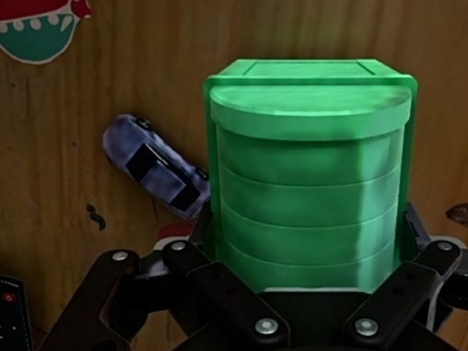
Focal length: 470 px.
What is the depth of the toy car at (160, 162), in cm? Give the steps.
Real size ≈ 3.0 cm
Opposite edges: (140, 186), (171, 149)
Apparent size = √((171 - 140)² + (186 - 149)²) = 48 px
Depth = focal length × real size / apparent size = 470 × 3.0 / 48 = 29.4 cm
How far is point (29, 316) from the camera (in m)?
0.353
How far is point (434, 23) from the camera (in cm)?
26.6
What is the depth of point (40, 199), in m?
0.315
